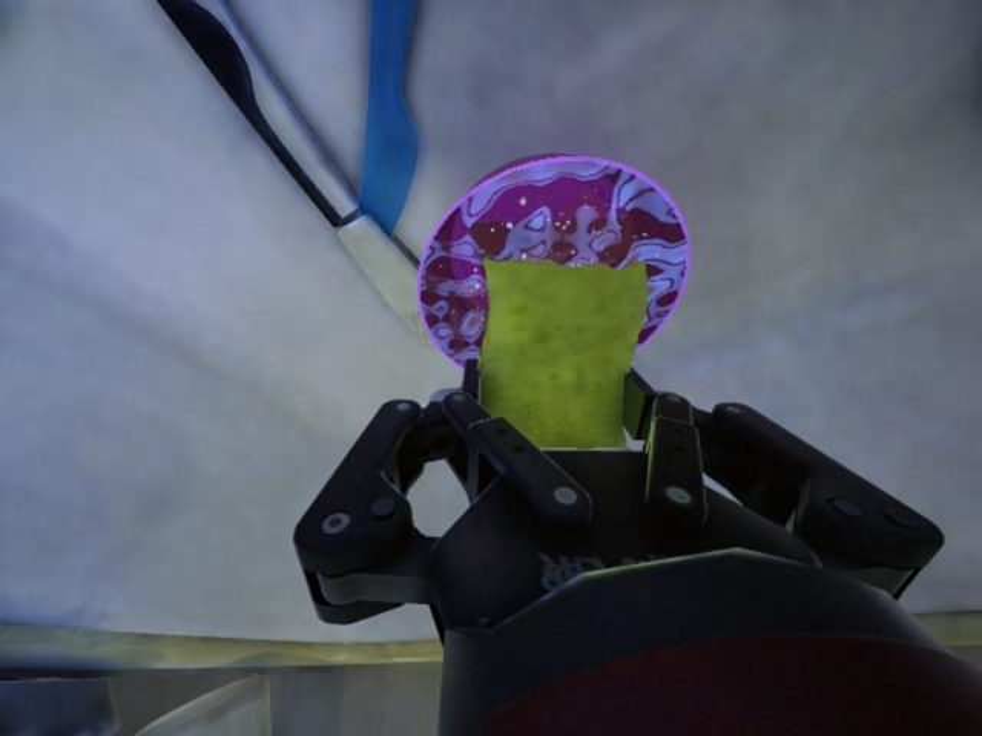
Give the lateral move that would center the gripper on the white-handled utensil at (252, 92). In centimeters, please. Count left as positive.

11.6

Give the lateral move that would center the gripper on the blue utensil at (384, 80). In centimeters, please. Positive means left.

6.6

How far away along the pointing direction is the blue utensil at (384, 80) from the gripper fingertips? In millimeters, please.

8

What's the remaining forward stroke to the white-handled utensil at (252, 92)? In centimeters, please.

0.6

